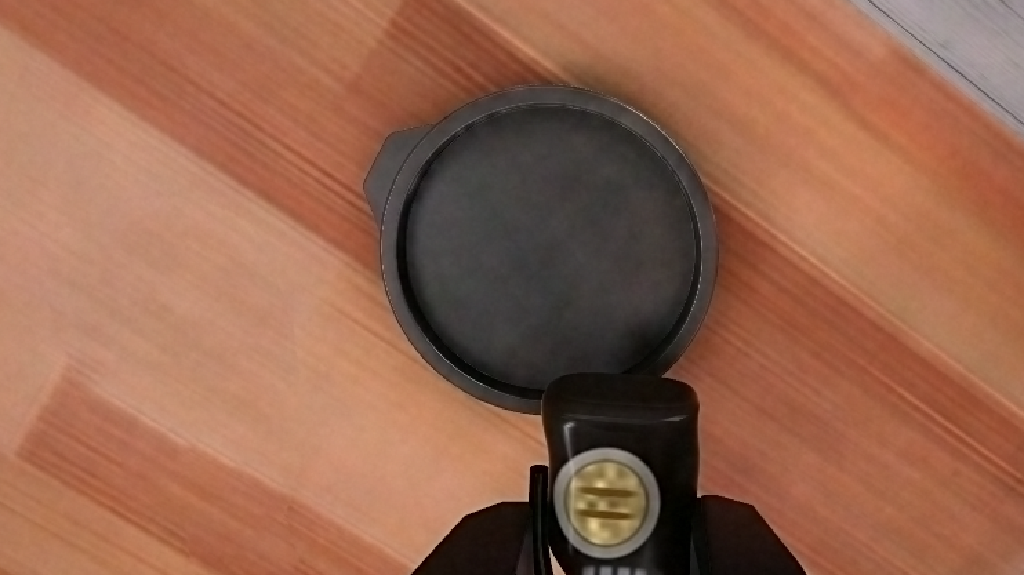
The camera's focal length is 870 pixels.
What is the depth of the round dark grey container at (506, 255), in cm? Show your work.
Real span ≈ 6.6 cm
Endpoints: (386, 294), (706, 192)
Span in pixels = √((706 − 386)² + (294 − 192)²) = 336 px
Distance from the camera = focal length × real span / span in pixels = 870 × 6.6 / 336 = 17.1 cm
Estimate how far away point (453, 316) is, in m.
0.179
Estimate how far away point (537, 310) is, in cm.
17.8
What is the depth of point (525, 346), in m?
0.180
